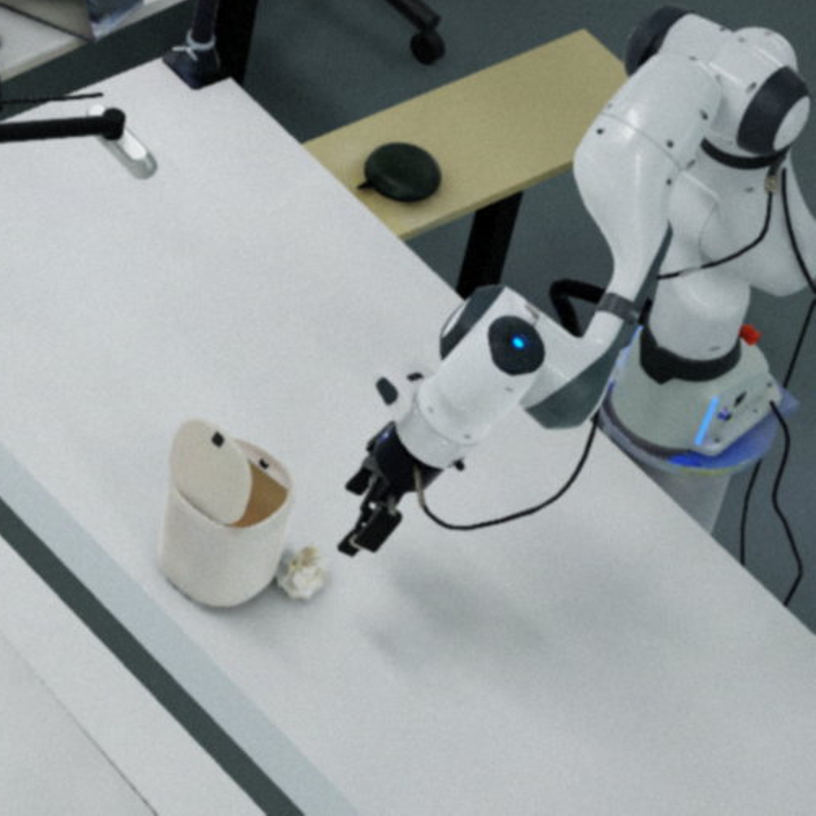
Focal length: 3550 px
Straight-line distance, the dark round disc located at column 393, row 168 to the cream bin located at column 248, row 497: 0.87 m.
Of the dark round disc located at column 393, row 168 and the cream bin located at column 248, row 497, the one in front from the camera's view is the cream bin.
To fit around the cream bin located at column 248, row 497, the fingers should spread 0.14 m.
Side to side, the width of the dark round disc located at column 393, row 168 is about 0.10 m.
